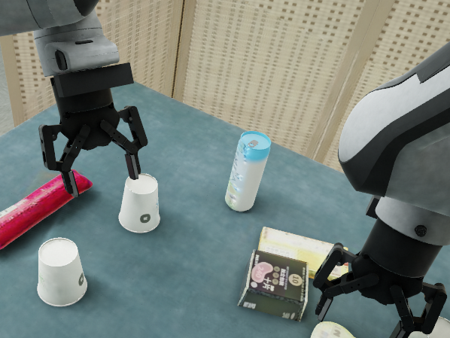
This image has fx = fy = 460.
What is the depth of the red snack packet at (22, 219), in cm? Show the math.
Actual size: about 4.7 cm
Opposite edges: (13, 205), (28, 229)
Apparent size = sqrt((28 - 13)^2 + (229 - 205)^2) = 28 px
Depth = focal length * actual size / apparent size = 460 * 4.7 / 28 = 77.2 cm
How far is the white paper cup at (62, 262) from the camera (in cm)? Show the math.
Actual size: about 10.0 cm
Opposite edges: (62, 238), (62, 306)
Apparent size = 306 - 238 = 68 px
Depth = focal length * actual size / apparent size = 460 * 10.0 / 68 = 67.6 cm
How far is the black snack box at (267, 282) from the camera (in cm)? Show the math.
Actual size: about 10.1 cm
Opposite edges: (243, 276), (307, 292)
Apparent size = sqrt((307 - 243)^2 + (292 - 276)^2) = 66 px
Depth = focal length * actual size / apparent size = 460 * 10.1 / 66 = 70.4 cm
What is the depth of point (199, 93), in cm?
146.3
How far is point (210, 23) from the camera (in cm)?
130.5
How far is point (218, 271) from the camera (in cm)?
75.6
